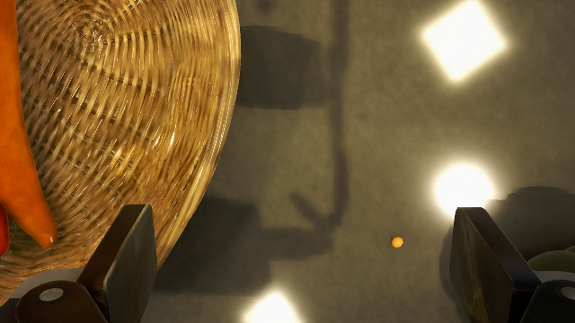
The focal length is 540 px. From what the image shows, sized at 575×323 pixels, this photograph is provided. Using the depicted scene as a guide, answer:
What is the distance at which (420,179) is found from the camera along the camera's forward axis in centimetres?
26.6

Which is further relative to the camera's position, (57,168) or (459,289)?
(57,168)

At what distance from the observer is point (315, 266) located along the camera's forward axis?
0.275 metres

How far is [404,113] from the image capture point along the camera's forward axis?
0.260 m

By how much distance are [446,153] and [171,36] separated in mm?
143

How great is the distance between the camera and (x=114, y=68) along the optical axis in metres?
0.254

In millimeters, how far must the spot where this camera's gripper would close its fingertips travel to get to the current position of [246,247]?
130

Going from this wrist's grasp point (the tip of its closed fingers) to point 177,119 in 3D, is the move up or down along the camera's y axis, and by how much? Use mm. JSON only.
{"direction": "up", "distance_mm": 36}

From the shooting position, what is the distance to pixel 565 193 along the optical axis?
0.870ft

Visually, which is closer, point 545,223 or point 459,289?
point 459,289

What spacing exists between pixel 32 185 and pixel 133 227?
0.491 ft

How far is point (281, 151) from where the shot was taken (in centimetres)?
26.5

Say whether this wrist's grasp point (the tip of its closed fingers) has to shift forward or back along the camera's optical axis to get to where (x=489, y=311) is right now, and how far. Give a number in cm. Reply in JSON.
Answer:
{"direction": "back", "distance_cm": 3.6}

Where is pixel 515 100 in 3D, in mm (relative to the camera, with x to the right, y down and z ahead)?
(109, -29, 258)

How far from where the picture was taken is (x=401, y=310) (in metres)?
0.278

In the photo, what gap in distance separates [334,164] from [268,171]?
33 millimetres

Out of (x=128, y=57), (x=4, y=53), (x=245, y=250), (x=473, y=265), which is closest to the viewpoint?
(x=473, y=265)

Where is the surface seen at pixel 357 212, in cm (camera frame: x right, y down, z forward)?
(3.5, 2.5, 26.9)

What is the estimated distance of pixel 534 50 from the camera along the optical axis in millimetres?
254

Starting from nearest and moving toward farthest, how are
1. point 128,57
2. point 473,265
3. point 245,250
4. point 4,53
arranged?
1. point 473,265
2. point 4,53
3. point 128,57
4. point 245,250

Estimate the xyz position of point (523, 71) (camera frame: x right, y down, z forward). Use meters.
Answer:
(0.112, -0.043, 0.255)

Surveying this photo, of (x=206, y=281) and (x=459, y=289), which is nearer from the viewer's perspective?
(x=459, y=289)

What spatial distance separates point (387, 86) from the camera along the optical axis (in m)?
0.258

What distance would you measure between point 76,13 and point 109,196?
0.087 metres

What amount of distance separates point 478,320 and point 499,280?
1.7cm

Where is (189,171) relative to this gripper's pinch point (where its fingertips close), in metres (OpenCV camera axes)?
(-0.044, -0.013, 0.070)

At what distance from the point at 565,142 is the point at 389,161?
0.085 m
